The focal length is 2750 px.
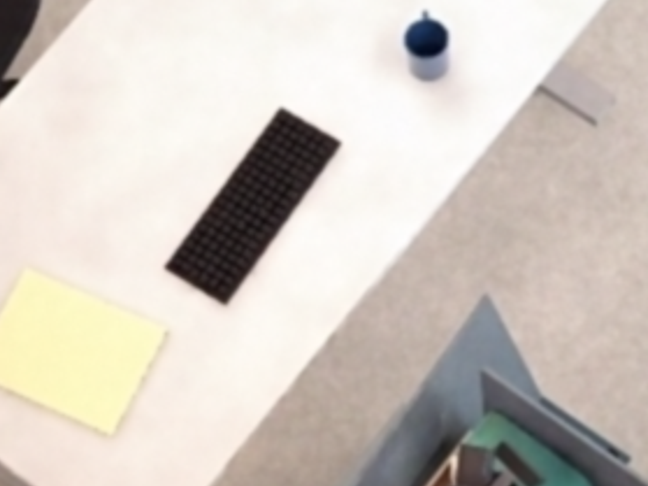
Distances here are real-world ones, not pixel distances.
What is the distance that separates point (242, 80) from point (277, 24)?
12.5 centimetres

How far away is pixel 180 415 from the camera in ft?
15.303

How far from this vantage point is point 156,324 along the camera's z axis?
473.1cm

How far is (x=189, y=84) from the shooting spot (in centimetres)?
490.2

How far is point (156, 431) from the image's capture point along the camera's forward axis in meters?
4.657

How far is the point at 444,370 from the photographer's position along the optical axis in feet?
15.092

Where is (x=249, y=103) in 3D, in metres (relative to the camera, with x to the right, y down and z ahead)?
(-0.132, -0.247, 4.878)

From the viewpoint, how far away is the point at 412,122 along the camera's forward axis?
4.838 metres

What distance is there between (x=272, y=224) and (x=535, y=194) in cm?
94.2

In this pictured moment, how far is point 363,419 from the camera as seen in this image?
5396 millimetres

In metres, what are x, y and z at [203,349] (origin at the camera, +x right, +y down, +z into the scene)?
(-0.206, 0.183, 4.706)

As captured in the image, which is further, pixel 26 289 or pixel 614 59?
pixel 614 59

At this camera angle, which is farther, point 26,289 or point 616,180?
point 616,180

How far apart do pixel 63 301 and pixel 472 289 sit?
1042 millimetres

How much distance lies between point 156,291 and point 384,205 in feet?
1.384

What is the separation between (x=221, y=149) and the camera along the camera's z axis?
190.85 inches

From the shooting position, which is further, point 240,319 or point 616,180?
point 616,180
